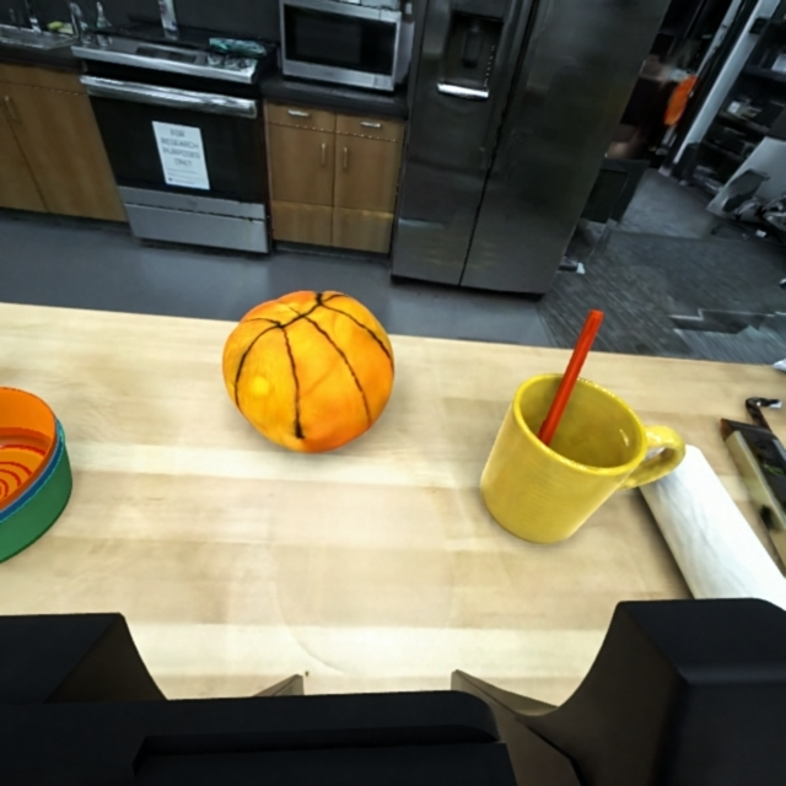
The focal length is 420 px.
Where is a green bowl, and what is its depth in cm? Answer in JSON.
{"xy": [50, 507], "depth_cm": 27.2}
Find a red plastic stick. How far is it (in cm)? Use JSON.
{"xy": [581, 353], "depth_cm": 28.4}
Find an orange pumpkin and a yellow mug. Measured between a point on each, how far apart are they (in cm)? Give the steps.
Orange pumpkin: at (302, 339), depth ~ 29.5 cm
Yellow mug: at (604, 452), depth ~ 31.0 cm
Gap across the image ~ 23.4 cm
Depth gap = 31.0 - 29.5 = 1.5 cm
Distance = sqrt(gap across the image**2 + depth gap**2) = sqrt(23.4**2 + 1.5**2) = 23.4 cm
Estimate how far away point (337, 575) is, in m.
0.286
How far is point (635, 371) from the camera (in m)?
0.488
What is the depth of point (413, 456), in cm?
36.4
